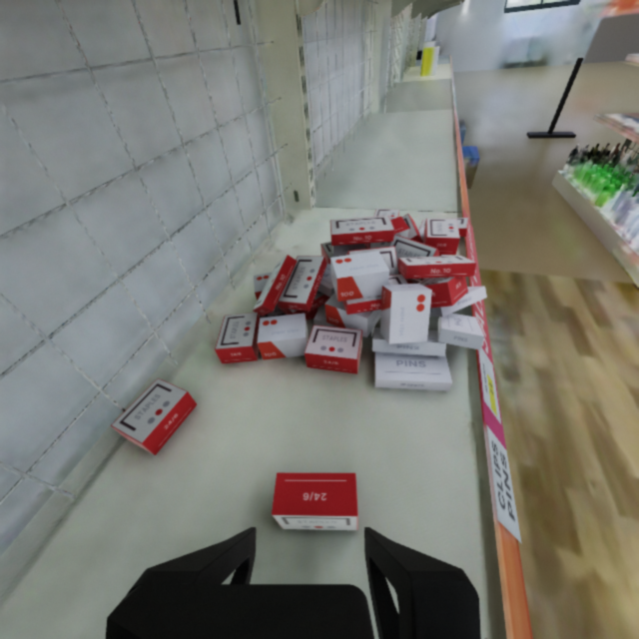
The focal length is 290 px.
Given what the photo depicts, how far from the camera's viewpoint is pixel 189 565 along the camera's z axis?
9.7 centimetres

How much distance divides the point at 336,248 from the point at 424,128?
88.5cm

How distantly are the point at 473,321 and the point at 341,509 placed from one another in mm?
220

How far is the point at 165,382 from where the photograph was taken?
0.913ft

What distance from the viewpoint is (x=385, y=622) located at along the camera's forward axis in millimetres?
122

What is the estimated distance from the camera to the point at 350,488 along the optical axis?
186 millimetres

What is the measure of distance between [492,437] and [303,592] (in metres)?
0.213

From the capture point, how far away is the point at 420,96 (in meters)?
1.397

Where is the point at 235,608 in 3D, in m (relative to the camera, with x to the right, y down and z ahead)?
(-0.023, 0.080, 0.081)

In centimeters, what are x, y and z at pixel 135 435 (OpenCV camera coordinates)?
(-15.2, 9.6, 24.2)

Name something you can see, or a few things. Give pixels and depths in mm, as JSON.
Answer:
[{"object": "red white box", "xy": [300, 491], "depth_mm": 187}]

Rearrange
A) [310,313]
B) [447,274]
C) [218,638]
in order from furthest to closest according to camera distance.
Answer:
1. [310,313]
2. [447,274]
3. [218,638]

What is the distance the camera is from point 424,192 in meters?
0.600

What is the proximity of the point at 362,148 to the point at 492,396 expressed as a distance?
82.5 cm

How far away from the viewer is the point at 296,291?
326mm

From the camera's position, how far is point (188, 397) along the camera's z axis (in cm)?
27.2

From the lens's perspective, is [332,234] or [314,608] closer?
[314,608]

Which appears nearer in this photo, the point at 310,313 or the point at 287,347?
the point at 287,347
